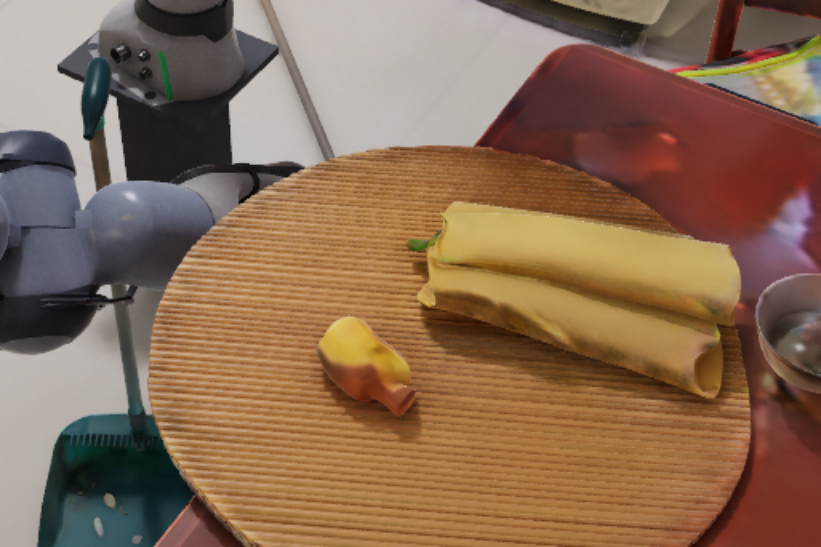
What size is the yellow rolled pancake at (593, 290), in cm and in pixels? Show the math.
Actual span ≈ 28.0 cm
Endpoints: (406, 244), (732, 325)
Apparent span = √((732 - 406)² + (325 - 244)²) = 336 px
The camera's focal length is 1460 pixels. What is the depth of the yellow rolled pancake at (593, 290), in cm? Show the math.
Depth = focal length · actual span / apparent span = 1460 · 28.0 / 336 = 121.7 cm
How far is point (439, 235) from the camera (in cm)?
122.6
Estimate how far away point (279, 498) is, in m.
1.099
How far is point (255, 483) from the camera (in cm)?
110.5
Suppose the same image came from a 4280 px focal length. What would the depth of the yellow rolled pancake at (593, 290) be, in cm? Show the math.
Depth = focal length · actual span / apparent span = 4280 · 28.0 / 336 = 356.7 cm
